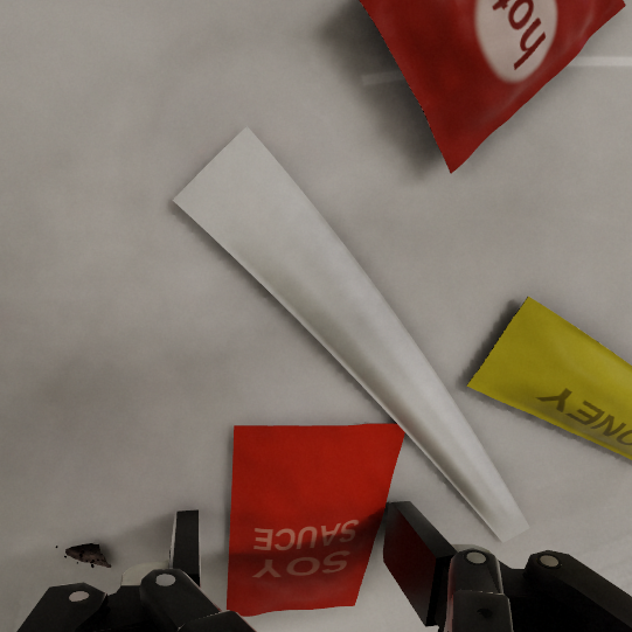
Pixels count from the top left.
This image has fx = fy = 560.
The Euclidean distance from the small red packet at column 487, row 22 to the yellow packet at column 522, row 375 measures 8.7 cm.
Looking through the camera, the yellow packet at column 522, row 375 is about 14.1 cm away.
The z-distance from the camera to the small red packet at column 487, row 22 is 9.1 cm.
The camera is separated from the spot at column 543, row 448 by 16.4 cm.
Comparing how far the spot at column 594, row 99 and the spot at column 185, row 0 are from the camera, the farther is the spot at column 594, row 99.
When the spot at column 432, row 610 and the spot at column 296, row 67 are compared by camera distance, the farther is the spot at column 432, row 610.
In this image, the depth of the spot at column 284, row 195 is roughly 11.2 cm.
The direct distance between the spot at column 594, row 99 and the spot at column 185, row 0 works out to 9.0 cm.
